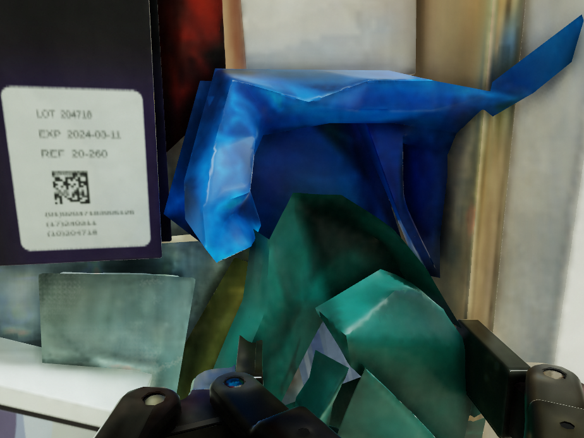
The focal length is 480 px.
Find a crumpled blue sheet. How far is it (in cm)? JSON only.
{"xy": [339, 112], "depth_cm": 16.8}
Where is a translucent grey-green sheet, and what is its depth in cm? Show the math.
Position in the image: (104, 310)
Edges: (39, 311), (186, 335)
Span in the image = √((186 - 39)² + (335 - 311)²) = 149 px
Actual span ≈ 5.5 cm
Depth = focal length · actual span / span in the image = 480 · 5.5 / 149 = 17.7 cm
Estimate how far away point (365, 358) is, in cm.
13.5
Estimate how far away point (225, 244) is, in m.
0.14
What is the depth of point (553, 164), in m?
0.16
